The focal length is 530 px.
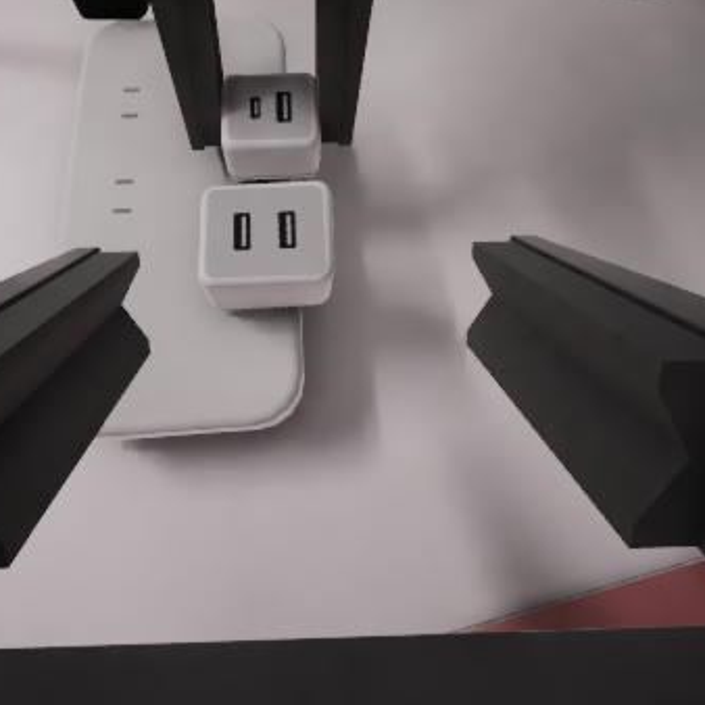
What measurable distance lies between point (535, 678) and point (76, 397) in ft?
0.230

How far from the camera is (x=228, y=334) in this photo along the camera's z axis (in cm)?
18.4

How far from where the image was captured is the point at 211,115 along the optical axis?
172mm

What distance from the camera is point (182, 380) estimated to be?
0.588ft

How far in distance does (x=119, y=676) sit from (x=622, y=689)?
0.019m

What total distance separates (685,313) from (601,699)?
2.02 inches

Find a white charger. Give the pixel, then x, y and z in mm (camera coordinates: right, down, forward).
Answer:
(286, 255), at (-21, -31, 159)

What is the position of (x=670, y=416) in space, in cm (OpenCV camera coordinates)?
(3.0, 0.5, 5.5)

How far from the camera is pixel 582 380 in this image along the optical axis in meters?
0.075

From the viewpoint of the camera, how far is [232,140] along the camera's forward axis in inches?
6.73

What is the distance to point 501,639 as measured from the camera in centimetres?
2.4

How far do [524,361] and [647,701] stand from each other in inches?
2.73

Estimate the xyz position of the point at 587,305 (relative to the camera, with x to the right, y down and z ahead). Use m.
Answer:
(0.028, -0.007, 0.067)

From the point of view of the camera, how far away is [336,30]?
15.5 cm

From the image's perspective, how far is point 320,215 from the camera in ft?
0.533
